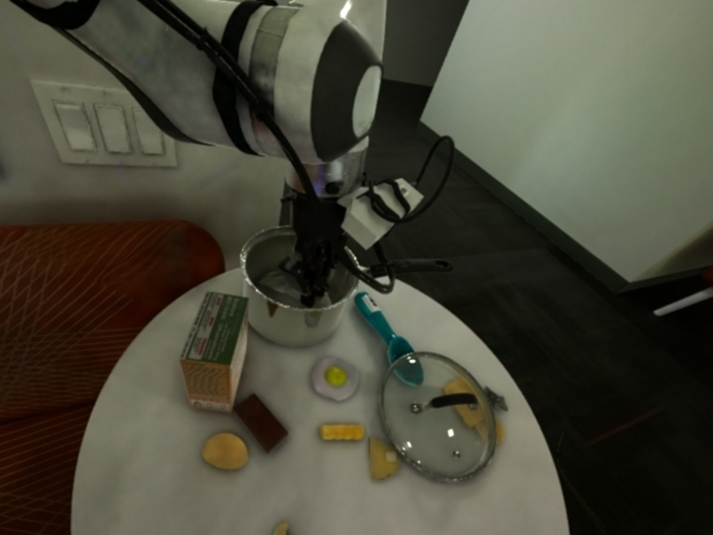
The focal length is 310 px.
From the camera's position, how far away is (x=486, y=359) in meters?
0.56

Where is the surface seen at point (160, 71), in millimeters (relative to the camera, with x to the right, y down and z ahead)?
(-133, -130, 205)

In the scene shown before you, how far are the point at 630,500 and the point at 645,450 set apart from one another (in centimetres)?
29.6

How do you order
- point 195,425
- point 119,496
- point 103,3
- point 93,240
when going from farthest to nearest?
point 93,240 > point 195,425 > point 119,496 > point 103,3

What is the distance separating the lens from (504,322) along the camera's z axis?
1.80m

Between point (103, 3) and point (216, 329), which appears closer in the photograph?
point (103, 3)

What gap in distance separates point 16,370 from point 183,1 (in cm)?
57.2

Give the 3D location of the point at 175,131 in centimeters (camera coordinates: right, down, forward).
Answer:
(-14.9, -10.8, 24.5)

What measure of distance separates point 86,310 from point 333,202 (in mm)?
400

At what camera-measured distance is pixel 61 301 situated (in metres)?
0.38

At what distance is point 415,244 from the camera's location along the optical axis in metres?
2.11

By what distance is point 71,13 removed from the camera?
5.65 inches

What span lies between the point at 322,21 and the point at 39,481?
0.73m

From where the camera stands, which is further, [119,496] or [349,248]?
[349,248]

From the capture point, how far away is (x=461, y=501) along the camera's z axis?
0.37m

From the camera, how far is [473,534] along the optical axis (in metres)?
0.35

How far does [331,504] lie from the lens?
0.32 m
